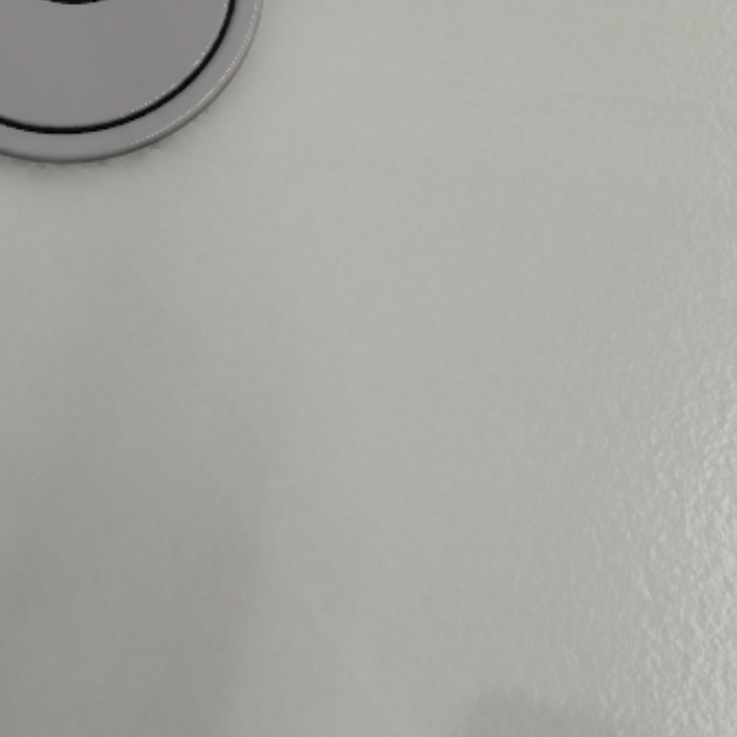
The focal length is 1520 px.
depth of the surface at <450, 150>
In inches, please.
The camera is 9.0 inches from the surface at <450, 150>.

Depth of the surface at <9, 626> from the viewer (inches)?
That's 8.2 inches.

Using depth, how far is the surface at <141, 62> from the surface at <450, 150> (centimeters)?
It's about 4.8 centimeters.

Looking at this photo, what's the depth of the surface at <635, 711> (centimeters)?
Depth: 20.9 centimeters.

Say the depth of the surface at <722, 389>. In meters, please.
I'd say 0.221 meters.

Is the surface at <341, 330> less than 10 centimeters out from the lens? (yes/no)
No.

